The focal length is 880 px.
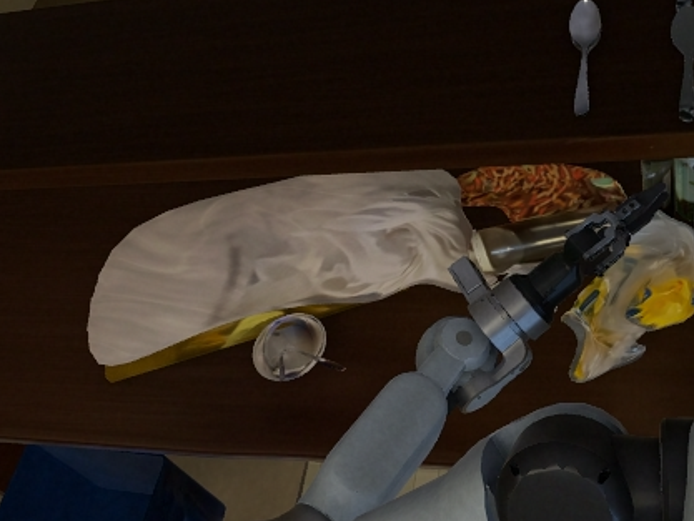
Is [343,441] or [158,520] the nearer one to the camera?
[343,441]

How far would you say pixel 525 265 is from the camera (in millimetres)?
1410

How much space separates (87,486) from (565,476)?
4.550 ft

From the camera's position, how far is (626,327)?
1.245 meters

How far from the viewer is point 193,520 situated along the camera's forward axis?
5.293 feet

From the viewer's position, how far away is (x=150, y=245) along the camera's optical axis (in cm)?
158.2

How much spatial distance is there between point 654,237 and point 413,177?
0.394 metres

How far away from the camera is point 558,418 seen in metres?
0.680

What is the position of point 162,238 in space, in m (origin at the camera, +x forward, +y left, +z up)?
(1.577, 0.328, 0.039)

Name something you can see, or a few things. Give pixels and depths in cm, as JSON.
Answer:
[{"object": "silver spoon", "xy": [584, 9], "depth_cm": 123.3}, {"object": "white cup", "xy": [308, 327], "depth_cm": 150.3}, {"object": "whitish cloth", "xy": [303, 225], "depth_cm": 144.1}]

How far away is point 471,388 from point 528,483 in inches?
12.94

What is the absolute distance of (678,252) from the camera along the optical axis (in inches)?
48.79

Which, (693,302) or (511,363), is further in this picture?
(693,302)

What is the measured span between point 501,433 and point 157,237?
100.1cm

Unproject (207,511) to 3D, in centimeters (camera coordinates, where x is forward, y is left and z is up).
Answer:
(165.5, 25.8, -46.6)

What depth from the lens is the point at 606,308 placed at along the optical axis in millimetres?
1267

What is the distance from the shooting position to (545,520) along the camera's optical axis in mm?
635

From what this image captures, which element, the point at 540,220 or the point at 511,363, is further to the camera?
the point at 540,220
